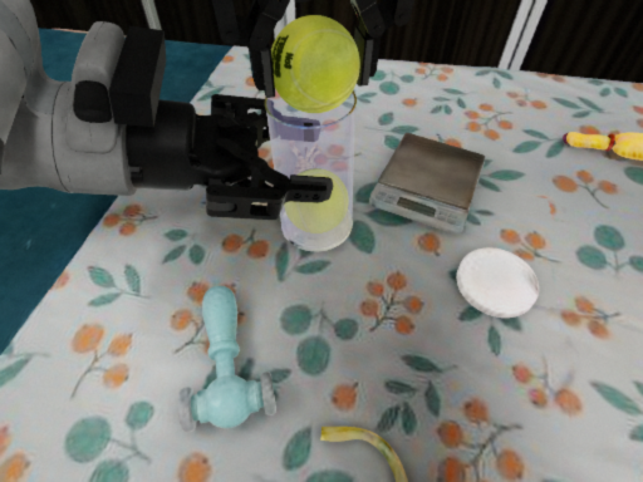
[request] What distance separates the yellow tennis ball @ [323, 82] from the white round lid @ [516, 281], in inches?
[reply] 10.6
[request] The spot at pixel [413, 208] closer than 8 inches to the lens? (Y/N)
[reply] N
[request] Which is further off, the kitchen scale @ [411, 185] or the spot at pixel [474, 291]?
[reply] kitchen scale @ [411, 185]
[request] Camera distance of the spot at pixel [624, 34], in inches?
[reply] 33.6
[request] Camera-to-yellow rubber chicken @ [628, 148] range, in inches?
[reply] 20.2
[request] Guess how far the spot at pixel [313, 185] is from the lens. In inches, please.
[reply] 14.1
